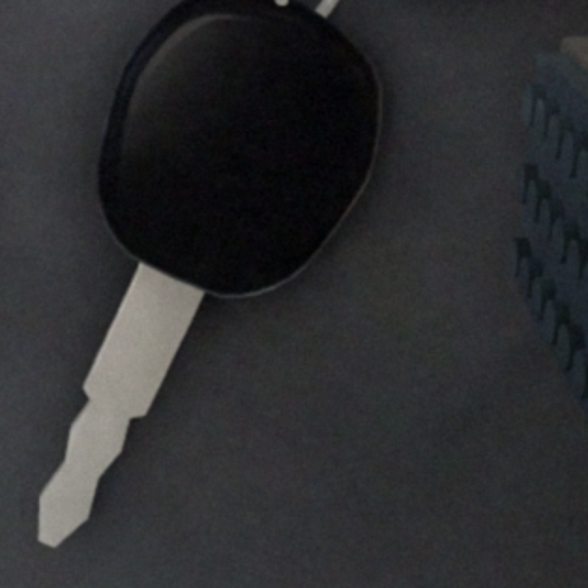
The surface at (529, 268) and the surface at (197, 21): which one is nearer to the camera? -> the surface at (529, 268)
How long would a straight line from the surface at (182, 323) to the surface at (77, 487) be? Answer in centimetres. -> 2.3 cm
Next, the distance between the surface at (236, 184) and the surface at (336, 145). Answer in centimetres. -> 1.1 cm
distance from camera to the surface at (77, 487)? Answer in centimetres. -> 14.7 cm
